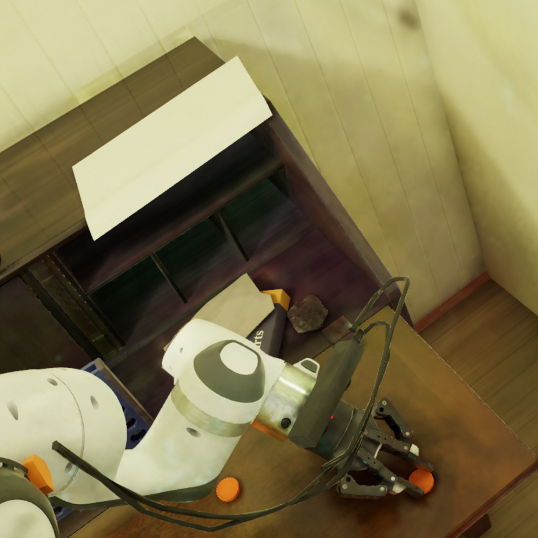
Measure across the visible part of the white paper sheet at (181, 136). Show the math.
Physical size ≈ 30.5 cm
Edge pixels: (82, 204), (256, 86)
Size in pixels = √((256 - 82)² + (204 - 86)²) = 210 px
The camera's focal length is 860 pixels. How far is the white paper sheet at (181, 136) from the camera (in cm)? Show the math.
Distance from the camera = focal length · physical size / size in pixels = 860 · 30.5 / 210 = 124.9 cm
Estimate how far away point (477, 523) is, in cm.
181.5
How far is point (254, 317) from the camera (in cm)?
129.5
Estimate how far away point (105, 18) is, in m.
1.374
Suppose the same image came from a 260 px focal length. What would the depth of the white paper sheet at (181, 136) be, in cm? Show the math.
Distance from the camera = focal length · physical size / size in pixels = 260 · 30.5 / 210 = 37.8 cm
